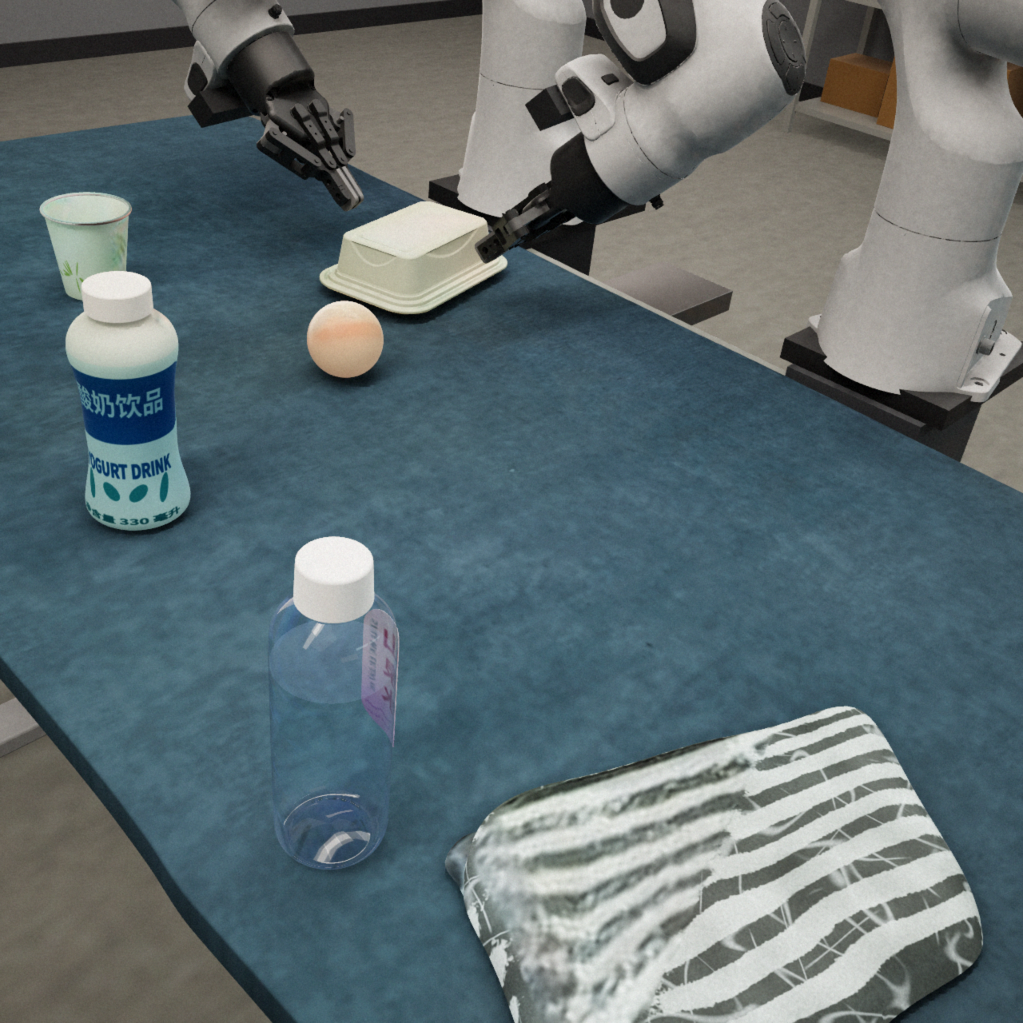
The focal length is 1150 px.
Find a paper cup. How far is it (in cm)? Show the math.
Pixel: (79, 250)
Edges: (54, 252), (127, 229)
Size in the image = √((127 − 54)² + (252 − 229)²) = 77 px
Actual size ≈ 6.8 cm
Depth = focal length × actual size ÷ size in the image = 1150 × 6.8 ÷ 77 = 101.6 cm
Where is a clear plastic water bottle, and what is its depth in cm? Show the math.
Pixel: (348, 820)
Edges: (270, 731), (394, 731)
Size in the image = 394 − 270 = 124 px
Actual size ≈ 5.7 cm
Depth = focal length × actual size ÷ size in the image = 1150 × 5.7 ÷ 124 = 52.9 cm
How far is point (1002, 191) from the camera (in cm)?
94.9
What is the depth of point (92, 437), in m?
0.747
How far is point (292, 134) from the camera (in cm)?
112.4
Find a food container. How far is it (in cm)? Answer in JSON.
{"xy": [417, 272], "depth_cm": 107.8}
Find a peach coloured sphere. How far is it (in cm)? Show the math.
Pixel: (353, 341)
Edges: (306, 339), (383, 339)
Size in the image = 383 − 306 = 77 px
Actual size ≈ 6.3 cm
Depth = focal length × actual size ÷ size in the image = 1150 × 6.3 ÷ 77 = 94.1 cm
